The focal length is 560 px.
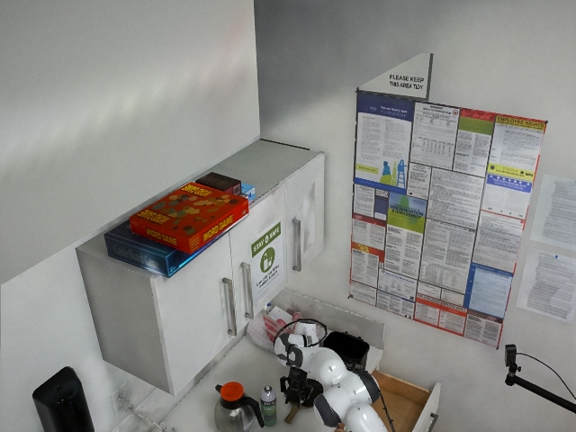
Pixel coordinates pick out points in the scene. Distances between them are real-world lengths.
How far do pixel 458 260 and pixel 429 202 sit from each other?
0.849ft

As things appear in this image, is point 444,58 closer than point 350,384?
No

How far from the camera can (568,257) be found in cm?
195.6

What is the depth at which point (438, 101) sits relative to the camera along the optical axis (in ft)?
6.42

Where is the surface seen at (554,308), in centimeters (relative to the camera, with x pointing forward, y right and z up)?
(206.4, 98.4, -34.0)

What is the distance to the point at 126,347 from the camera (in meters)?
1.81

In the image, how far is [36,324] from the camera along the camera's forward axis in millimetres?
1649

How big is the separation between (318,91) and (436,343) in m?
1.19

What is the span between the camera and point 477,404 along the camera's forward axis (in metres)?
2.46

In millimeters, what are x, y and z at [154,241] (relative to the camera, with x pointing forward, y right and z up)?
(1582, -378, -72)

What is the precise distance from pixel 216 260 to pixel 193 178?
0.44 metres

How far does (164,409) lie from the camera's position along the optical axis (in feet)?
7.50

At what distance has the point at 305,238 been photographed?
232.7 centimetres

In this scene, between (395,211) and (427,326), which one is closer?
(395,211)

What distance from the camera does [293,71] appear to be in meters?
2.21

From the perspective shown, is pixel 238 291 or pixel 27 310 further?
pixel 238 291

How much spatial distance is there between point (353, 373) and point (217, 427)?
0.72 meters
